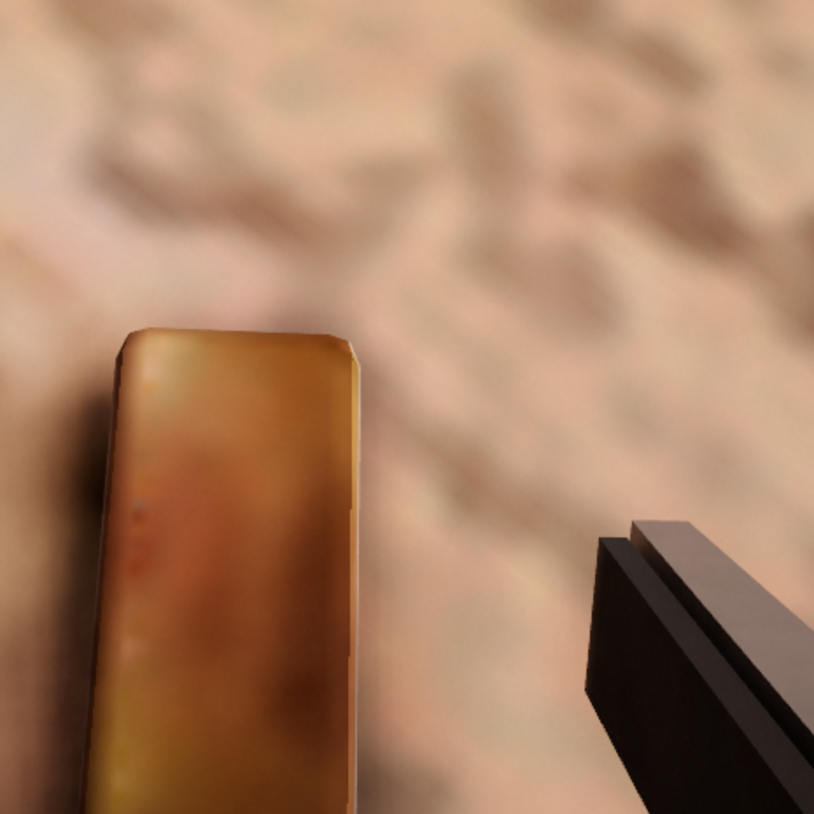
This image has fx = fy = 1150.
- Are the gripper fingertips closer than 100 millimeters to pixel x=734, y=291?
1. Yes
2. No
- 1
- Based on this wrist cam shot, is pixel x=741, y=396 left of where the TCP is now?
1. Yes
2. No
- 2
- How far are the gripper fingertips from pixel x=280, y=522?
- 0.013 meters
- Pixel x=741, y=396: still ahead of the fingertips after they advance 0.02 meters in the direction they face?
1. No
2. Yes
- 2
